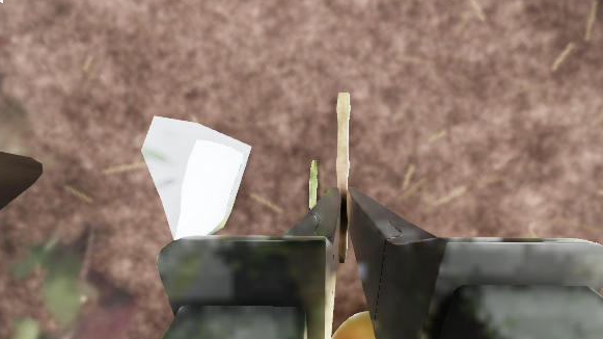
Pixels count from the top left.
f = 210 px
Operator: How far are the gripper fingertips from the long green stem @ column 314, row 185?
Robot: Roughly 7.3 cm.
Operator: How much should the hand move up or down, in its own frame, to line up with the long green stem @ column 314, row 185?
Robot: Down: 2.6 cm.
